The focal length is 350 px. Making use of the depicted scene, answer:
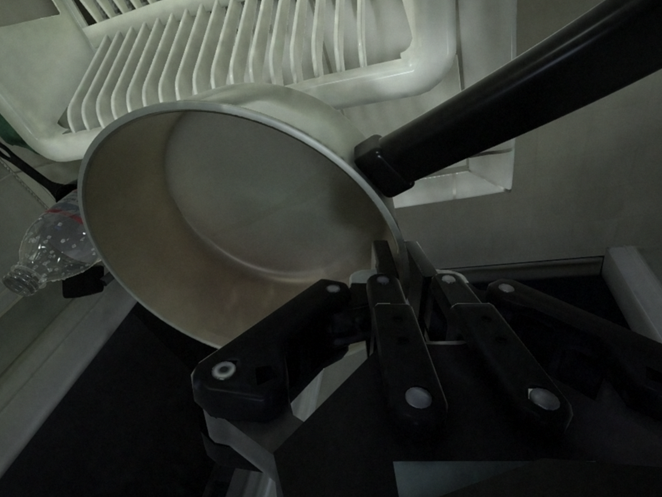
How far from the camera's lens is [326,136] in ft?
0.412

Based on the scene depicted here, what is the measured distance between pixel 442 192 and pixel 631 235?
1.474 meters

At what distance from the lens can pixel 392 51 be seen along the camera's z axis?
0.296 metres

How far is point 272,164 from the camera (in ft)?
0.628

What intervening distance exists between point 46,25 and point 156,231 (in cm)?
23.3

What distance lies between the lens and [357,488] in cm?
6.1

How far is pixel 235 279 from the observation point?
0.246m

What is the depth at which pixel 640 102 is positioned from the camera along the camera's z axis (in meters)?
1.066

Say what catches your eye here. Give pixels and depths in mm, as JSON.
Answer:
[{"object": "white dish rack", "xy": [96, 63], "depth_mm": 301}]

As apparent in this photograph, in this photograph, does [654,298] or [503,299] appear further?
[654,298]

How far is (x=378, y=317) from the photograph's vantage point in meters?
0.097

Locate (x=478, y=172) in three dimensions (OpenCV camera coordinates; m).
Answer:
(0.152, -0.079, 0.354)

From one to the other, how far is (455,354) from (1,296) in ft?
1.923

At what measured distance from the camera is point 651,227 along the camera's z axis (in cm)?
133.5

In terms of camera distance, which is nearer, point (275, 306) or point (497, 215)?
point (275, 306)

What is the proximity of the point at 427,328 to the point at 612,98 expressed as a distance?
1.359 meters

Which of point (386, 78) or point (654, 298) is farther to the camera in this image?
point (654, 298)

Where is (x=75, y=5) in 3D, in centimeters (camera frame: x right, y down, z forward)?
(-22.4, -21.3, 30.4)
